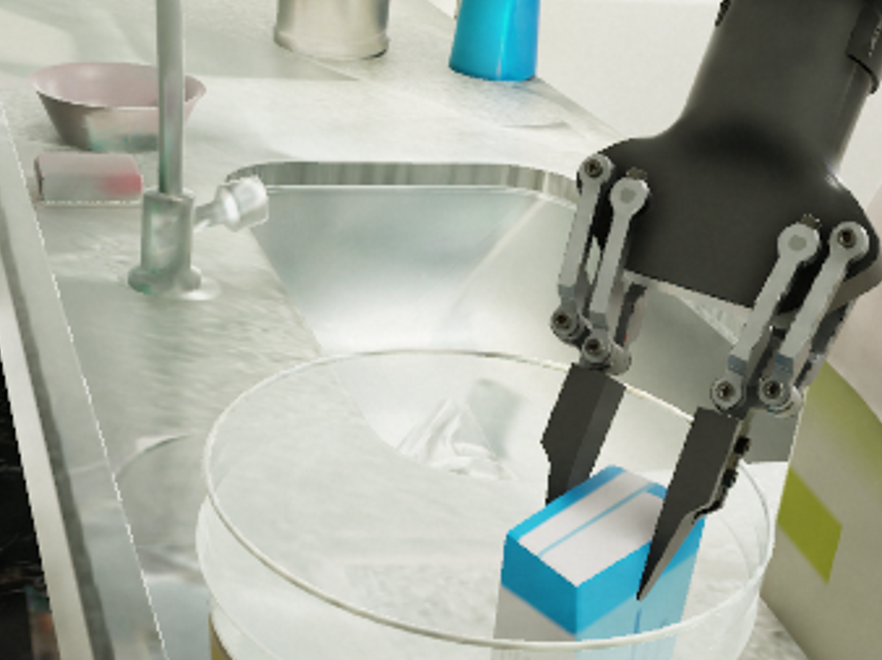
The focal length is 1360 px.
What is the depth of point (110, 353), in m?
0.785
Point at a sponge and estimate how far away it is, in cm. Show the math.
Location: (56, 170)
Edge pixels: (36, 176), (140, 176)
Apparent size = 140 − 36 = 104 px
True size ≈ 7.3 cm
Distance from the camera = focal length × true size / apparent size = 1360 × 7.3 / 104 = 95.5 cm
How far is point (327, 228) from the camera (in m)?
1.160
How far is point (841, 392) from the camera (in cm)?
55.6
